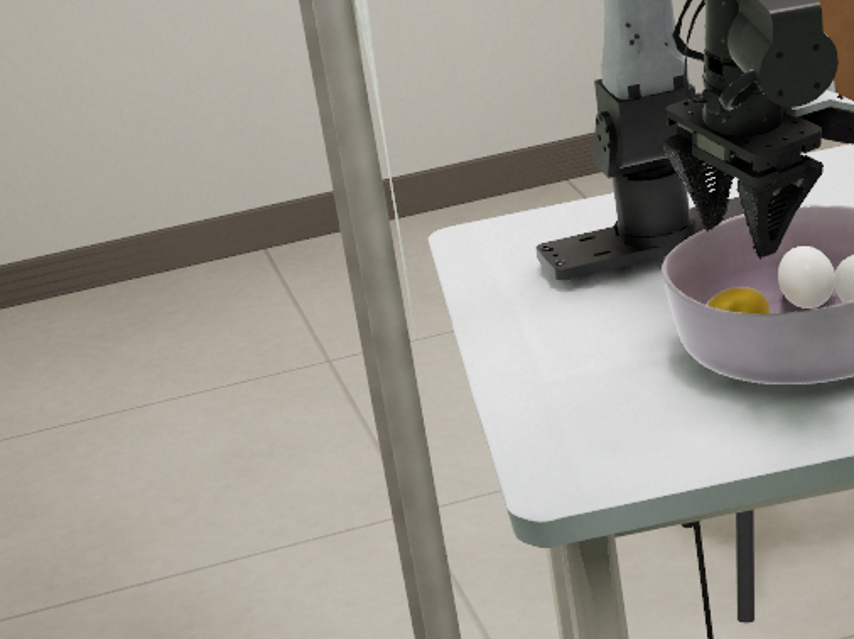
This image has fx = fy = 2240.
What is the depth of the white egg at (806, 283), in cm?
180.6
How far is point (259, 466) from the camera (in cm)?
335.3
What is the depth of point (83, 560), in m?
3.146
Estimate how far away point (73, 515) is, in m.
3.282
